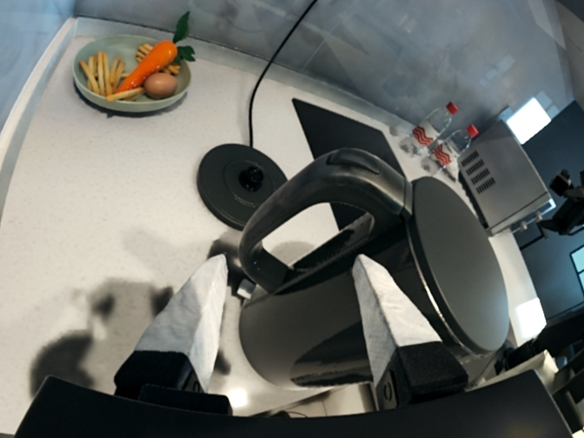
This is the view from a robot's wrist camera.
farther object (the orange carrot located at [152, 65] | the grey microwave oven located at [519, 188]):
The grey microwave oven
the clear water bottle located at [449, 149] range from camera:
74cm
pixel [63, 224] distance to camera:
23cm
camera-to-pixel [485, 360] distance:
80cm
